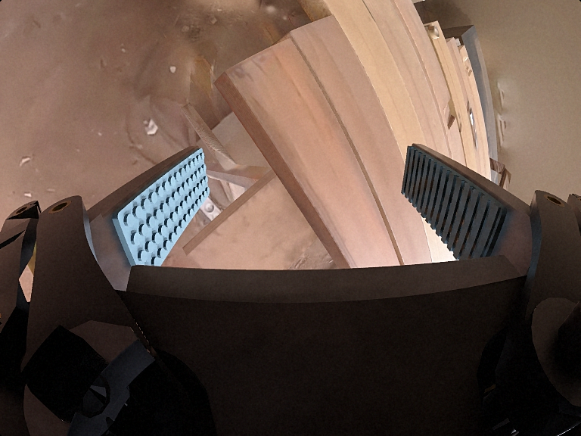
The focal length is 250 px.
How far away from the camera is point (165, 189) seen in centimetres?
6.7

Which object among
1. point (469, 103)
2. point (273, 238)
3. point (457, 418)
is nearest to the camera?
point (457, 418)

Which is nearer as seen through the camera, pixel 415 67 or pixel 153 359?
pixel 153 359

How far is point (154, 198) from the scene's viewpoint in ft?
0.199

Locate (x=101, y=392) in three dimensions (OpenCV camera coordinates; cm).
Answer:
(-1.3, 1.2, 1.1)

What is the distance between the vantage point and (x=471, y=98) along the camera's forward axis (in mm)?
615

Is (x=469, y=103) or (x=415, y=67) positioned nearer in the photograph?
(x=415, y=67)

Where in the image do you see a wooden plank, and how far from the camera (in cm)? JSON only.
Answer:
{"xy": [343, 197], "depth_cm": 34.6}

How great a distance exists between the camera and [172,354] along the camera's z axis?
18 mm

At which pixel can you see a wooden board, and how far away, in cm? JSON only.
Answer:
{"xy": [237, 237], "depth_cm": 32.0}

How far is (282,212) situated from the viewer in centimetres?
35.1

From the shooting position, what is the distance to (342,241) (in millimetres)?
361

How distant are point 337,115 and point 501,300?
336mm

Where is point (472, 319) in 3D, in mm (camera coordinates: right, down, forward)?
(18, 10, 19)

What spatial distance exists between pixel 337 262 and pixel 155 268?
0.403m

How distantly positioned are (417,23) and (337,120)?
0.394 meters

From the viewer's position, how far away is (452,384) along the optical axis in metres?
0.014

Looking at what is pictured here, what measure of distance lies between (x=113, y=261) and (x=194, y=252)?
0.850 feet

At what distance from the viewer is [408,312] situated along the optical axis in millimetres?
21
